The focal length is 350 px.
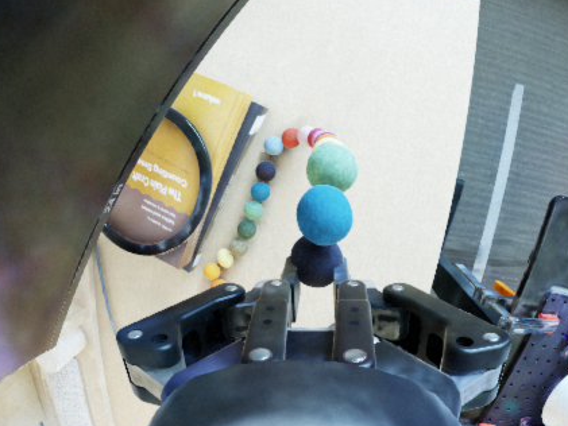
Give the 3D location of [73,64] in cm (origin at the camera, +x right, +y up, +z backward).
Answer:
(-13.6, 9.2, -18.3)

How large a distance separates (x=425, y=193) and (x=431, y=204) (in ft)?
0.057

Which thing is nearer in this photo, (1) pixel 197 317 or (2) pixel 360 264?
(1) pixel 197 317

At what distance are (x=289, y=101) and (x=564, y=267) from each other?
469 millimetres

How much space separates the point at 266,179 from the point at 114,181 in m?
0.203

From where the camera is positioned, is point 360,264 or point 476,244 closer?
point 360,264

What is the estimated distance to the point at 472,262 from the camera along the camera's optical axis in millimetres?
1186

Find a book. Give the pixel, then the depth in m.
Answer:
[250,131], 0.445 m

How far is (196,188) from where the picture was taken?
1.390ft

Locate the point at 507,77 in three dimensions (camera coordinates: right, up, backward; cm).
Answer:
(81.3, 50.2, -104.0)

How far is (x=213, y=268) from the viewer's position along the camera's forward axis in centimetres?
49.3

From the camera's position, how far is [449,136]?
436mm

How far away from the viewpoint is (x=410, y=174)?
454mm

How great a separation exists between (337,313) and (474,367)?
4.8 cm

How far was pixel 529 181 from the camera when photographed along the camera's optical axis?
1.096 m

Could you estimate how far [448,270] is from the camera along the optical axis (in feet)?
2.929

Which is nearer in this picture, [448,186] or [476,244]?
[448,186]

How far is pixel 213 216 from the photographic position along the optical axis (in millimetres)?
476
